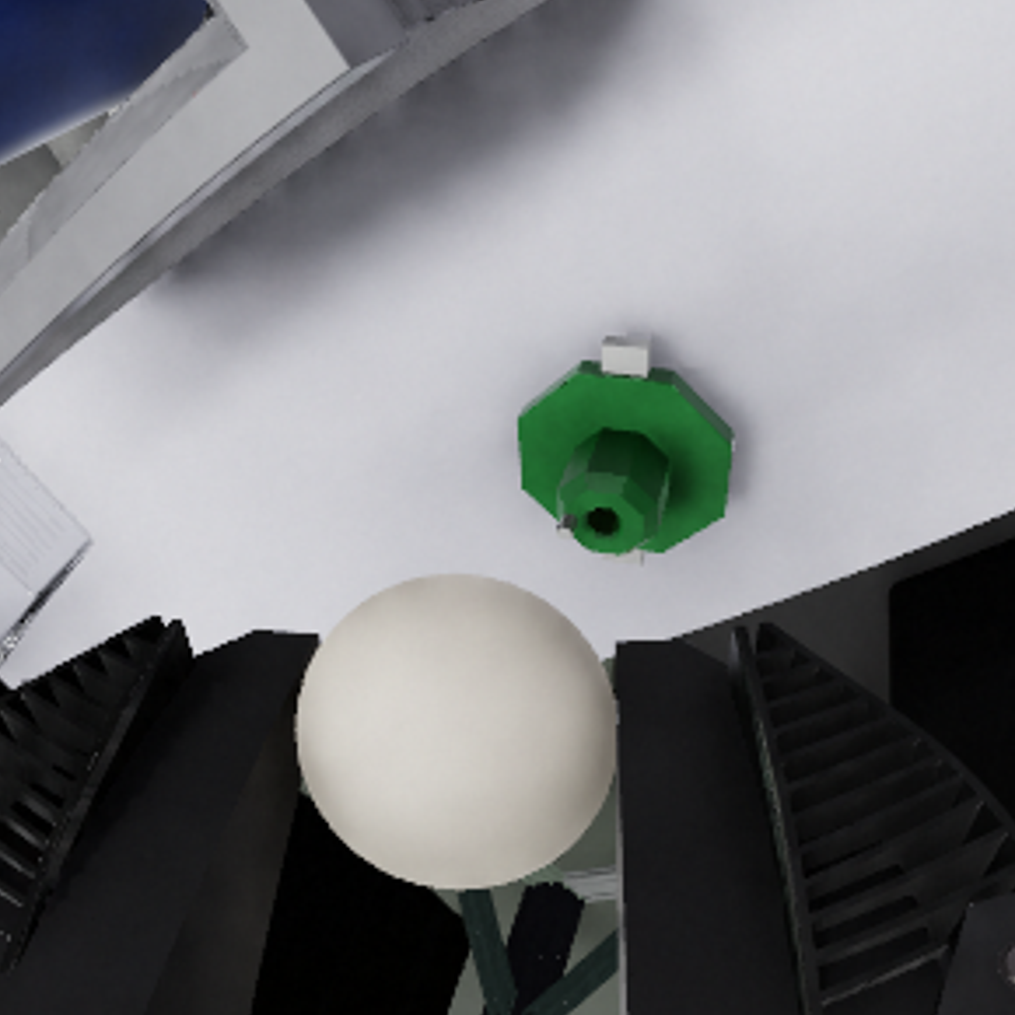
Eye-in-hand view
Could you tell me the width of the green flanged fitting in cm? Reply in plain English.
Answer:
Looks like 4.8 cm.
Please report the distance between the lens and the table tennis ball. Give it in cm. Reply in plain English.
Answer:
Somewhere near 8.6 cm.
